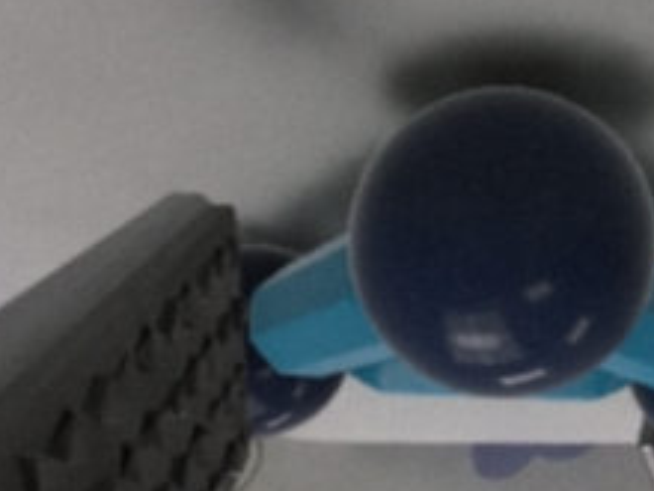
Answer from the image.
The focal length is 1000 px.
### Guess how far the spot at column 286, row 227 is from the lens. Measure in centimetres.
17.4 cm

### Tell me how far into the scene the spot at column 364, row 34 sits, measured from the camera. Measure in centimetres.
10.3 cm

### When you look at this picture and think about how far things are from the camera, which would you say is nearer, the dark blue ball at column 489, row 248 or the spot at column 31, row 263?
the dark blue ball at column 489, row 248

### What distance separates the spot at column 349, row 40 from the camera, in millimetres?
104 mm

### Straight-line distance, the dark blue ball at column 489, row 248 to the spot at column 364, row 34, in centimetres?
2.6 cm

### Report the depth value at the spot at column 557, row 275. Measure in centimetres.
9.2 cm

